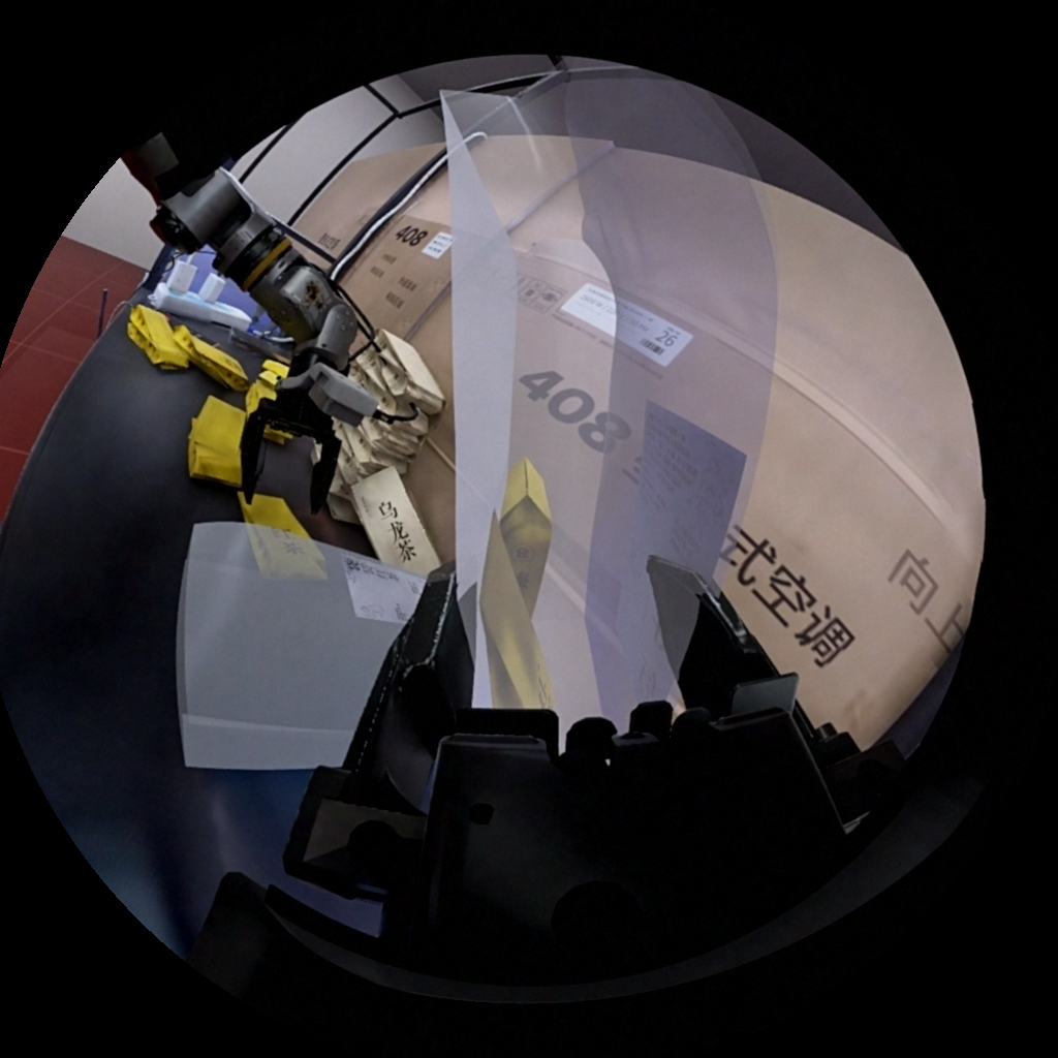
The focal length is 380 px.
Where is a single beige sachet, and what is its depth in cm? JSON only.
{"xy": [398, 537], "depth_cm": 38.1}
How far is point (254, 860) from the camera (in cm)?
10.1
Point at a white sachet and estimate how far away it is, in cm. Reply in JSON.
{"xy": [393, 345], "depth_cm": 39.3}
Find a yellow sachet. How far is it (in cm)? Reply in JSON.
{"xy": [159, 334], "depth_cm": 28.4}
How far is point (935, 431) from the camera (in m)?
0.186
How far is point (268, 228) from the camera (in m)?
0.193
